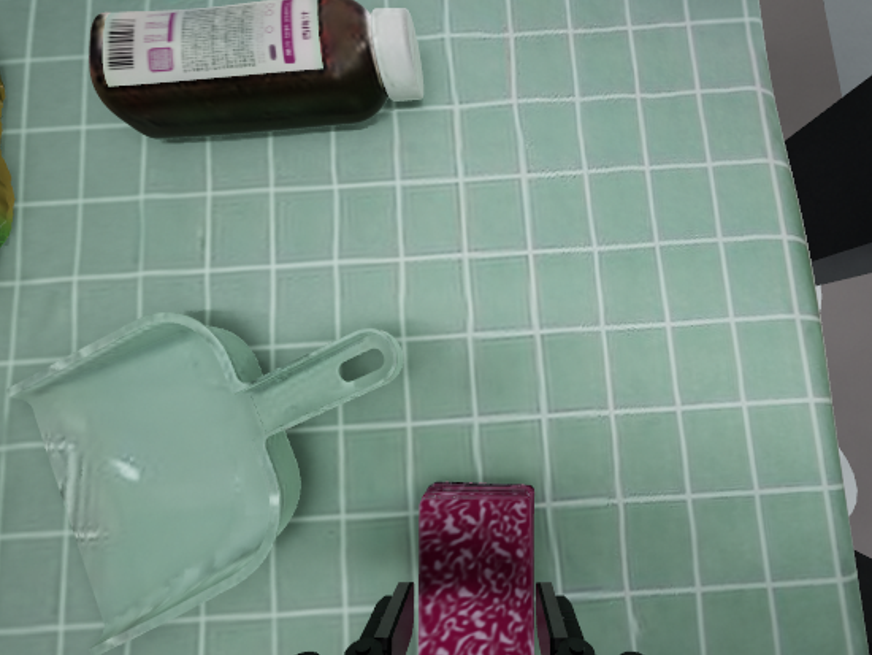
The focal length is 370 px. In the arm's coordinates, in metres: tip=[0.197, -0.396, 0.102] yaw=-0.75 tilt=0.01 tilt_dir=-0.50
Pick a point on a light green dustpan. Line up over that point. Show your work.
Light green dustpan: at (126, 429)
Spot straight below the gripper: (476, 581)
Error right in the picture ≈ -0.194 m
Error up in the picture ≈ 0.073 m
Picture right, in the arm's axes = (cos(yaw), sin(yaw)) = (cos(-0.75), sin(-0.75)) = (0.732, -0.682)
Picture up, in the arm's axes = (-sin(yaw), cos(yaw)) = (0.682, 0.732)
Move = error right × picture right + error up × picture up = -0.194 × (0.732, -0.682) + 0.073 × (0.682, 0.732) = (-0.092, 0.186) m
New position = tip + move = (0.197, -0.396) + (-0.092, 0.186) = (0.105, -0.210) m
Length of the move = √((-0.092)² + 0.186²) = 0.208 m
Lined up before the move (within 0.02 m)? 0.208 ≥ 0.02, so no
